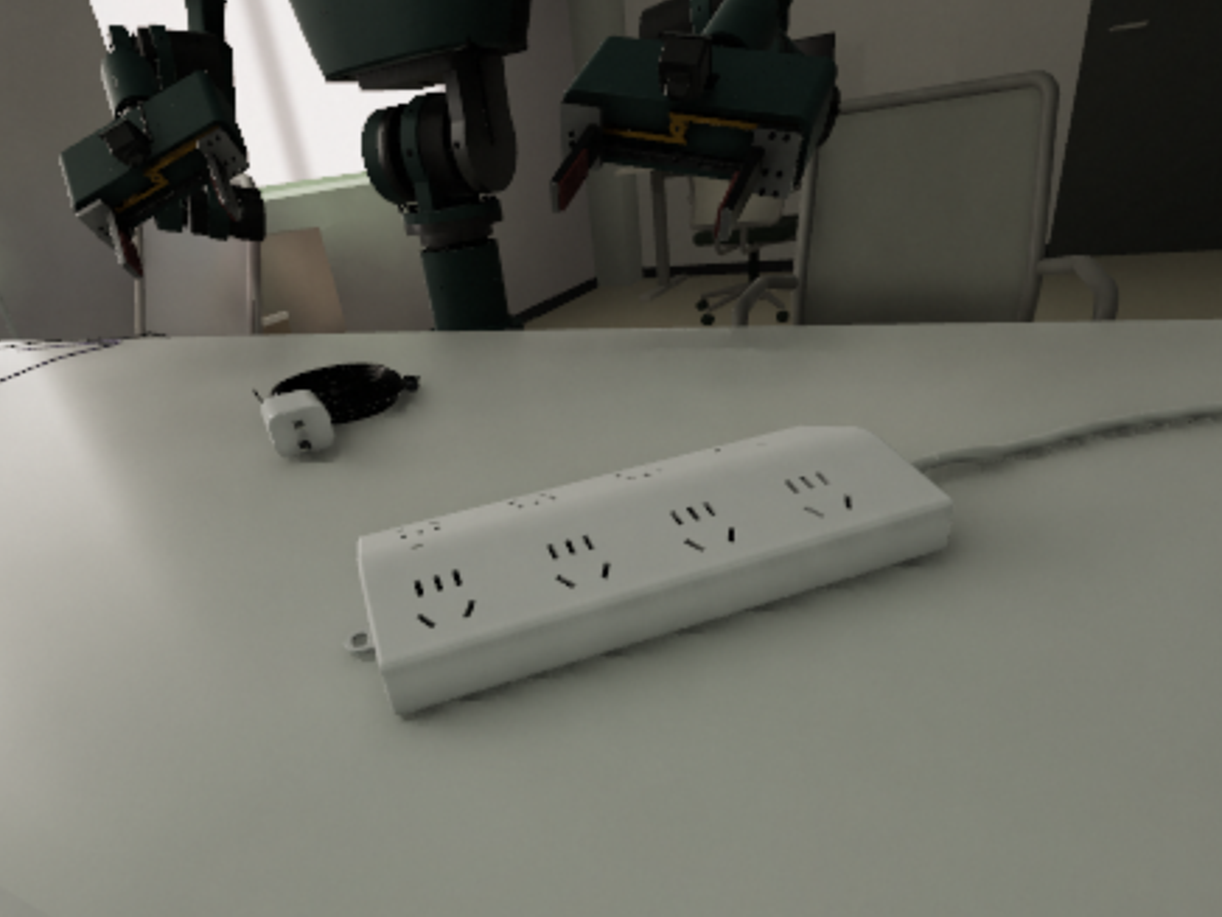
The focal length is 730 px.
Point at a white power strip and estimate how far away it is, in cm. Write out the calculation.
Pixel: (696, 542)
Endpoints: (350, 635), (910, 464)
Size in the image = √((910 - 350)² + (635 - 464)²) = 586 px
Physical size ≈ 21.3 cm
Distance = focal length · physical size / size in the image = 730 · 21.3 / 586 = 26.5 cm
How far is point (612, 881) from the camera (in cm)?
16.6
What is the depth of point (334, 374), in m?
0.57
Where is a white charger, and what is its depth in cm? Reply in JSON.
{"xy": [329, 399], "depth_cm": 49.7}
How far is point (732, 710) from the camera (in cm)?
20.9
